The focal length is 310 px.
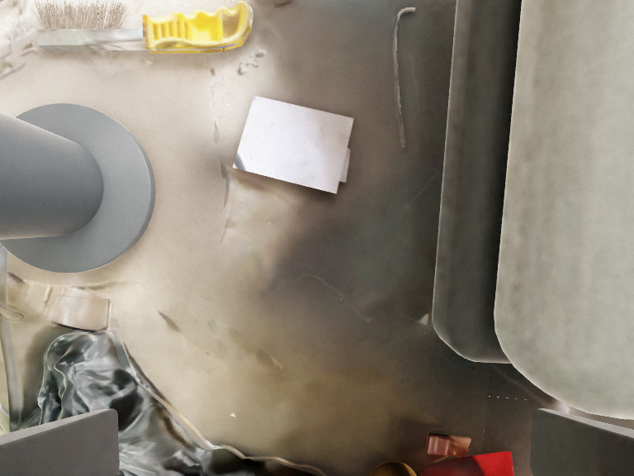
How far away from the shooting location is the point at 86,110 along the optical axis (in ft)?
0.962

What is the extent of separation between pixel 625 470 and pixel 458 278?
18.7 cm

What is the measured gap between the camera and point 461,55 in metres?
0.235

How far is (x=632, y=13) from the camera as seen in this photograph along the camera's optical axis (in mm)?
130

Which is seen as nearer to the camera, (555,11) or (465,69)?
(555,11)

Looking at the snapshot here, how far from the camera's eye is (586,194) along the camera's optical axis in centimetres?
14.0

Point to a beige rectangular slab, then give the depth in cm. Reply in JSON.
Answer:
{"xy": [96, 311], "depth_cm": 31.2}

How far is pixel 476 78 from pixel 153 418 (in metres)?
0.391

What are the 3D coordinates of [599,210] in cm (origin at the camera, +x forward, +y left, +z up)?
(13.7, -12.3, 1.2)

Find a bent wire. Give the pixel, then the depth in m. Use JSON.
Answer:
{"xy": [397, 88], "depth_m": 0.310}

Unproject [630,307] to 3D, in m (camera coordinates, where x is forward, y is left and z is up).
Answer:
(0.132, -0.131, -0.029)

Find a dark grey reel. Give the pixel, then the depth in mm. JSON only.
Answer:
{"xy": [54, 224], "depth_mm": 248}

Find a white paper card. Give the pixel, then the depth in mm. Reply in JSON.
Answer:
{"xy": [291, 149], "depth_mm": 302}

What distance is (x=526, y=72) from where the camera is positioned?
6.80 inches

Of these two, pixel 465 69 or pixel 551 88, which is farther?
pixel 465 69

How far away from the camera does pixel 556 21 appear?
0.503 ft

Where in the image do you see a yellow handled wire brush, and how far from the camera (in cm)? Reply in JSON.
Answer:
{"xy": [210, 38], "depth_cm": 28.9}

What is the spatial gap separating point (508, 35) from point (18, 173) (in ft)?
1.070

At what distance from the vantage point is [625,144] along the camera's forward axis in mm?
132

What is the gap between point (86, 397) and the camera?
276 millimetres

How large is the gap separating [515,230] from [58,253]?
0.368 m

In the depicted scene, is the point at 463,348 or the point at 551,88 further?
the point at 463,348
